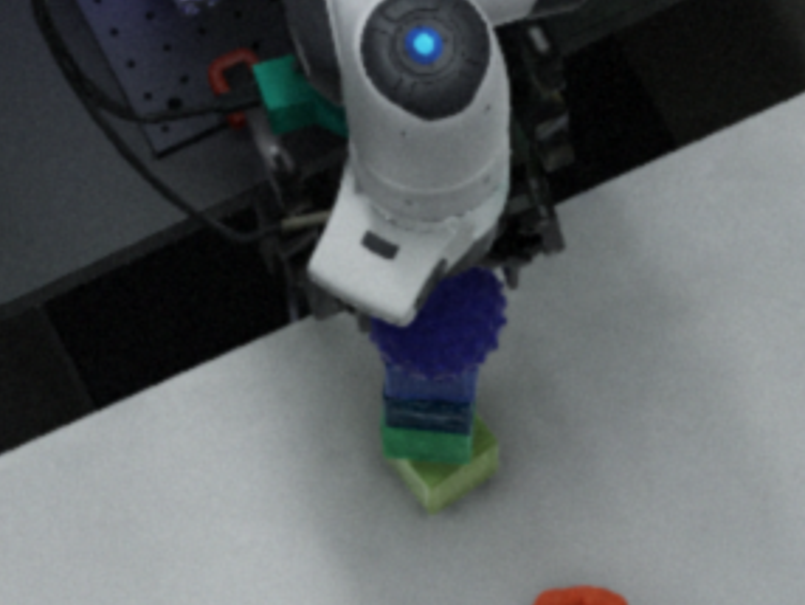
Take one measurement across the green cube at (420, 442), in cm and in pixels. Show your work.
Actual span ~ 5.7 cm
Endpoints: (383, 437), (472, 451)
Span in pixels = sqrt((472 - 383)**2 + (451 - 437)**2) = 90 px
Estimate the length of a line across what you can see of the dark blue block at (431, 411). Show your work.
Actual span ~ 5.5 cm
Endpoints: (383, 404), (472, 417)
Span in pixels = sqrt((472 - 383)**2 + (417 - 404)**2) = 90 px
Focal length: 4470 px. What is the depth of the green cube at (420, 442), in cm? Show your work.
Depth = focal length * actual span / span in pixels = 4470 * 5.7 / 90 = 283.1 cm
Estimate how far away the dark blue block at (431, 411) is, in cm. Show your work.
Depth = focal length * actual span / span in pixels = 4470 * 5.5 / 90 = 273.2 cm
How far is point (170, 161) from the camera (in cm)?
285.1
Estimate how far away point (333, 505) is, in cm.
287.7
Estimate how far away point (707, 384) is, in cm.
289.7
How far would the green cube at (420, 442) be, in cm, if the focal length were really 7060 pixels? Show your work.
Depth = focal length * actual span / span in pixels = 7060 * 5.7 / 90 = 447.1 cm
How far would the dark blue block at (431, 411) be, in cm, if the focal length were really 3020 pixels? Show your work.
Depth = focal length * actual span / span in pixels = 3020 * 5.5 / 90 = 184.6 cm
